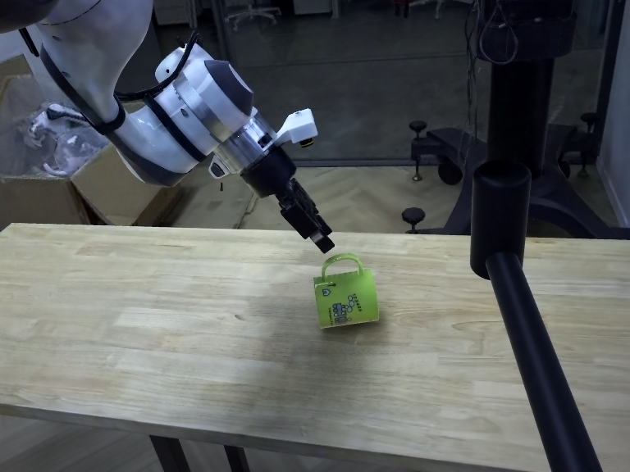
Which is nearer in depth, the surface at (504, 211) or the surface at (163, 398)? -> surface at (504, 211)
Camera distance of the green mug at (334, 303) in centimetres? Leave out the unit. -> 90.1
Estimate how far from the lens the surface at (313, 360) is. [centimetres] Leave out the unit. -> 89.4
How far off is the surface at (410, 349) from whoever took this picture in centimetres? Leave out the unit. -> 88.9
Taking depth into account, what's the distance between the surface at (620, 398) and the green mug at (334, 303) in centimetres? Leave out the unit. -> 41.7
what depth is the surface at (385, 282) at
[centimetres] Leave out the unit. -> 103.5
